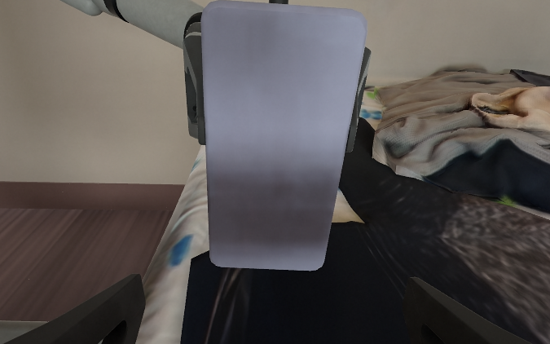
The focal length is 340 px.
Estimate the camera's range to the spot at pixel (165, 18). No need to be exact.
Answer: 38 cm
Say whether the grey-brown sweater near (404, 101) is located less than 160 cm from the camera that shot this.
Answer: yes
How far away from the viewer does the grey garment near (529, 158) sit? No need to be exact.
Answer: 45 cm
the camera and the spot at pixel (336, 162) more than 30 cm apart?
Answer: no
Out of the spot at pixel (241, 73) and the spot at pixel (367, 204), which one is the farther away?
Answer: the spot at pixel (367, 204)
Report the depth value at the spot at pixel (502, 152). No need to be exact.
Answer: 46 cm
